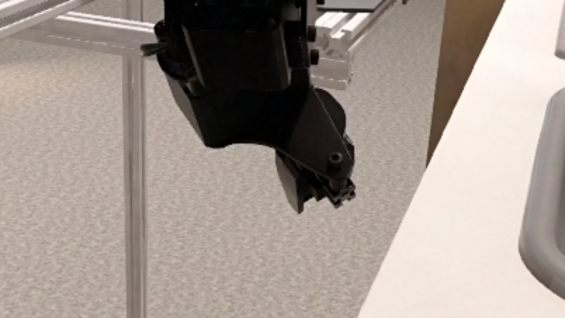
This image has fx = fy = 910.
<question>Give me the direct distance from the spot at x=156, y=210 to the spot at x=430, y=204.
Options: 1.0 m | 0.6 m | 1.5 m | 0.4 m</question>
<answer>1.5 m</answer>
<question>Give me the direct distance from the spot at x=489, y=221 to the spot at x=263, y=196.
Options: 2.3 m | 1.6 m | 3.3 m | 4.7 m</question>
<answer>1.6 m</answer>
<question>Give me the direct distance from the spot at x=486, y=263 to the spot at x=242, y=168.
Options: 0.8 m | 0.6 m | 1.7 m | 1.2 m</question>
<answer>1.7 m</answer>
<question>Give me the range from the camera to the spot at x=222, y=208.
Options: 8.0 m | 0.9 m | 3.9 m | 1.9 m</question>
<answer>1.9 m</answer>
<question>Which sits closer to the camera, the spot at x=489, y=221 or the spot at x=242, y=168, in this frame?
Options: the spot at x=489, y=221 | the spot at x=242, y=168</question>
<answer>the spot at x=489, y=221</answer>
<question>Say the depth of the spot at x=263, y=196.
Options: 4.2 m | 1.9 m | 0.9 m | 0.4 m</question>
<answer>1.9 m</answer>
<question>The spot at x=430, y=204 is how far from the camera?
Options: 1.7 m | 3.8 m | 0.8 m | 0.4 m</question>
<answer>0.4 m</answer>
<question>How far away does the spot at x=156, y=210 sit from the point where this was shot?
Options: 1.1 m | 1.8 m</question>
<answer>1.8 m</answer>
